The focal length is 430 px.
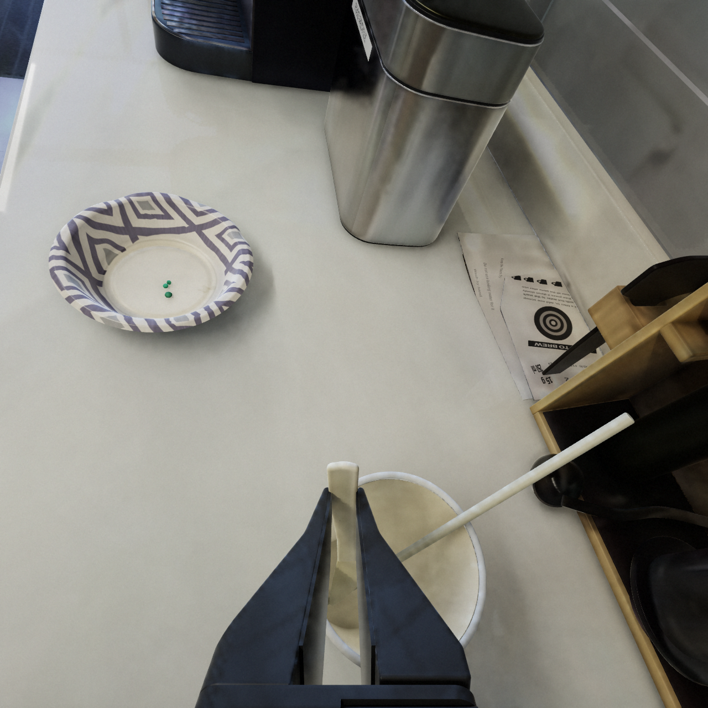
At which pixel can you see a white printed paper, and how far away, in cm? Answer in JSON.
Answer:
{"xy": [517, 255], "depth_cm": 52.4}

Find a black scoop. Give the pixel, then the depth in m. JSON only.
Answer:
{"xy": [555, 486], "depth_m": 0.368}

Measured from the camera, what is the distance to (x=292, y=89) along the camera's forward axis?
59.5 cm

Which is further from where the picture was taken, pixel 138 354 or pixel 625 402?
pixel 625 402

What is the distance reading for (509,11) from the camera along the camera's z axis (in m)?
0.33

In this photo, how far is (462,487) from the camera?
1.164 ft

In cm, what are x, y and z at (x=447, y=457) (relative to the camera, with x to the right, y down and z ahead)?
(7.9, 8.8, 36.5)

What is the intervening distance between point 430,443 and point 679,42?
435 millimetres

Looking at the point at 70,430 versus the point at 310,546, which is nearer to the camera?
the point at 310,546

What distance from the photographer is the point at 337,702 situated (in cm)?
9.0

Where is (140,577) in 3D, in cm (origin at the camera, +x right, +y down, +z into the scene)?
(-13.5, 14.1, 27.1)

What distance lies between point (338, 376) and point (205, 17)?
0.52m

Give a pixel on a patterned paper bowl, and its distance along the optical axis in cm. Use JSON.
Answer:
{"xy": [128, 280], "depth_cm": 37.6}

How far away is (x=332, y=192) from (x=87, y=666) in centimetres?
46.8

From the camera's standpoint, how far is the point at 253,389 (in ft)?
1.16

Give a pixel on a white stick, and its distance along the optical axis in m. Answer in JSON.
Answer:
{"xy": [554, 464], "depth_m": 0.191}

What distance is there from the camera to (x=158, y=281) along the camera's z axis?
15.03 inches

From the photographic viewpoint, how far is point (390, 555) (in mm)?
132

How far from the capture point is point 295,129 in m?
0.55

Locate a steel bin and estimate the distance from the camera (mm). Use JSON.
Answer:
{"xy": [414, 161], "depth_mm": 390}

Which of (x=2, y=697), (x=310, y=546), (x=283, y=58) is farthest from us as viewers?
(x=283, y=58)

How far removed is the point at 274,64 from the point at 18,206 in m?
0.36
